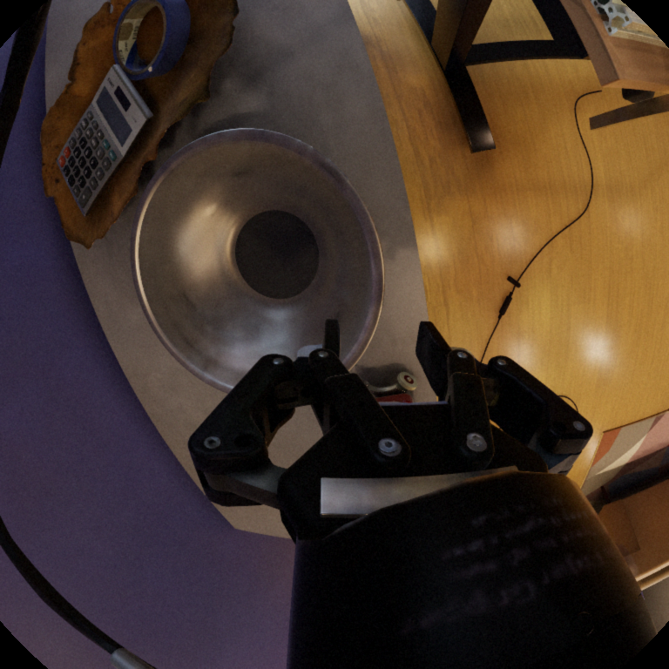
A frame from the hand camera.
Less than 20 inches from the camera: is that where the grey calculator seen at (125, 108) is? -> Yep.
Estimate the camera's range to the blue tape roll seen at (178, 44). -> 6.0 inches.
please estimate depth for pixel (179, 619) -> 12.9 inches.
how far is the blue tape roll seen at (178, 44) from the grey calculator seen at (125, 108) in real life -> 3.1 inches.
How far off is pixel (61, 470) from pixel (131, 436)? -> 5.6 inches.
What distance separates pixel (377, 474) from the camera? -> 2.8 inches.
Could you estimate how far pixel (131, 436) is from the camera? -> 15.5 inches.
